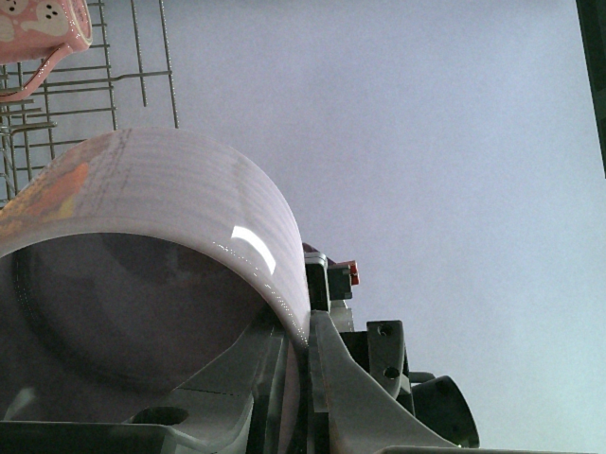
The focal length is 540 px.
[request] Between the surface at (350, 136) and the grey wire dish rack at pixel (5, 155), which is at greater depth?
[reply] surface at (350, 136)
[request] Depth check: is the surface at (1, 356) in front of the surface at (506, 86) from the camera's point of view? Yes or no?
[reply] Yes
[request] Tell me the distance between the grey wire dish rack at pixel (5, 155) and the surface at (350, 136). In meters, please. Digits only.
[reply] 0.476
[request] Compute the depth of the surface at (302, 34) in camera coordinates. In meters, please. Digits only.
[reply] 0.846
